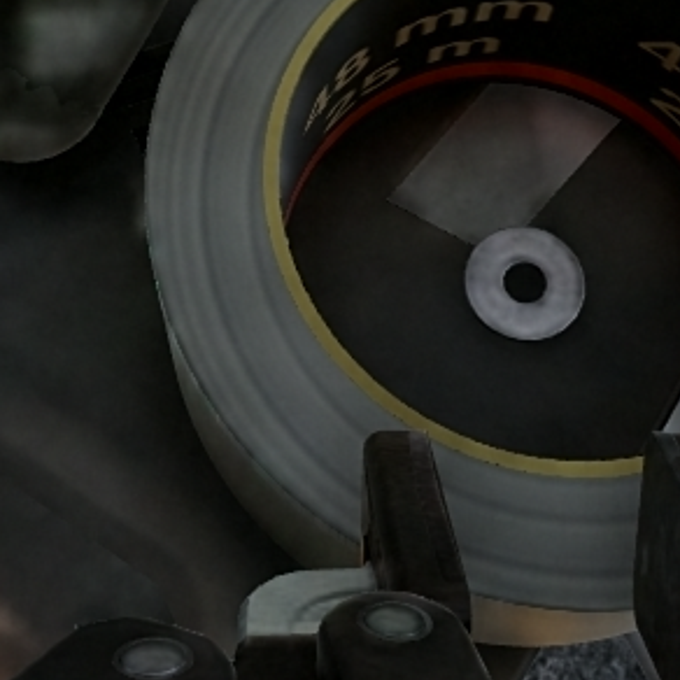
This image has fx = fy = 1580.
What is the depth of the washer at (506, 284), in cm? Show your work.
Physical size: about 2.0 cm
Edges: (464, 284), (584, 284)
Size in pixels = 584 - 464 = 120 px
Depth = focal length * physical size / size in pixels = 1580 * 2.0 / 120 = 26.3 cm
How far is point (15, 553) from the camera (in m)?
0.23
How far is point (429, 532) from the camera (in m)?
0.14
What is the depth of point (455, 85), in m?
0.27
